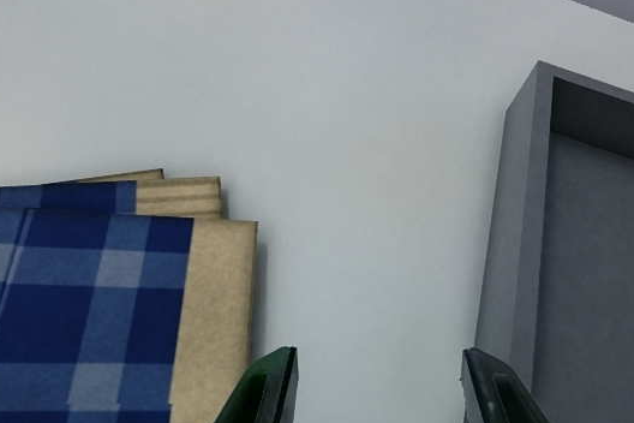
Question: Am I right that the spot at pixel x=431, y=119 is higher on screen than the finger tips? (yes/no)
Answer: yes

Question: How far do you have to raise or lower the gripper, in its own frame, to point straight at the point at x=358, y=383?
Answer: down by 2.6 inches

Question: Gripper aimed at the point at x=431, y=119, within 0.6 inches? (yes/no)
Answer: no

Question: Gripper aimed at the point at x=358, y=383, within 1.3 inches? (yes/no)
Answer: no

